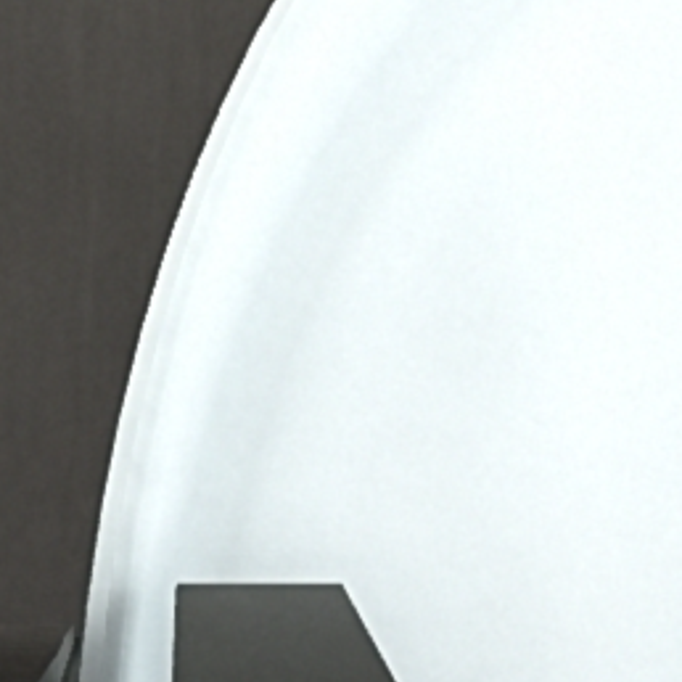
Give me the direct distance from the spot at (165, 307) to the spot at (11, 149). Use centimetres. Best guess: 14.0 centimetres.
What is the depth value of the spot at (604, 411) (centimetres)? I'd say 13.6 centimetres.
How far away from the viewer does the spot at (11, 149) sit (centimetres)? Around 23.5 centimetres.
Compute the depth of the spot at (318, 99) in camera coordinates. Use centimetres. 12.1 centimetres from the camera.
which is deeper the spot at (633, 371) or the spot at (159, 149) Probably the spot at (159, 149).
How distant is the spot at (633, 371) from the spot at (159, 149) (centimetres)? It's about 11.7 centimetres.
